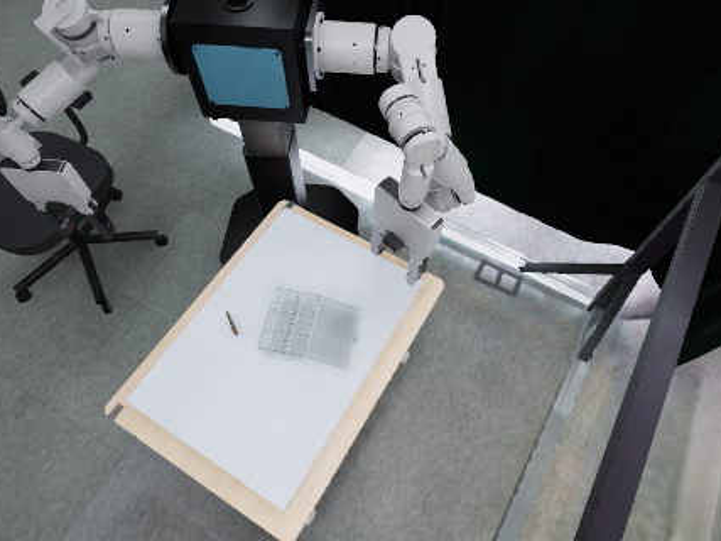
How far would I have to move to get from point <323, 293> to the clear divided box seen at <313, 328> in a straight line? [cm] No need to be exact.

Roughly 13 centimeters.

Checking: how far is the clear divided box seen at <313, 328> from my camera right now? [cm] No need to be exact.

Roughly 132 centimeters.

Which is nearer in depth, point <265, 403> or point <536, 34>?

Point <265, 403>.

